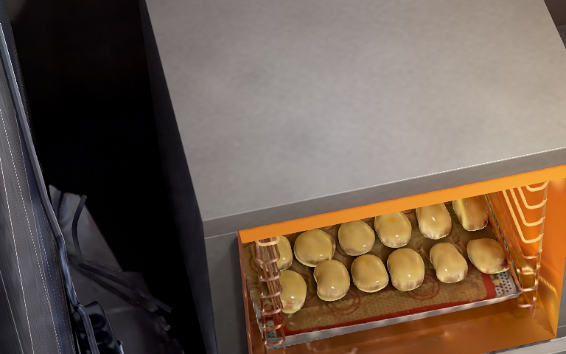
Please tell me the depth of point [210, 37] as seen from the camera. Answer in a sentence. Seen from the camera, point [210, 37] lies at a depth of 239 cm.
Given 570 cm, is point [144, 151] nearer the camera than that? Write 1 for yes and 0 for no. 1
At what distance from the camera does point [257, 212] appear? Answer in a sentence. Measured from the camera, point [257, 212] is 221 cm away.
Say the depth of point [516, 343]. Answer in a sentence. Along the camera's viewing axis, point [516, 343] is 252 cm out.
whats closer to the camera point [322, 119] or point [117, 166]
Answer in a sentence. When point [322, 119] and point [117, 166] are compared by distance to the camera, the closer is point [322, 119].
Checking: how far is point [242, 91] from my camera right now? Answer in a sentence. The camera depth at point [242, 91] is 233 cm.
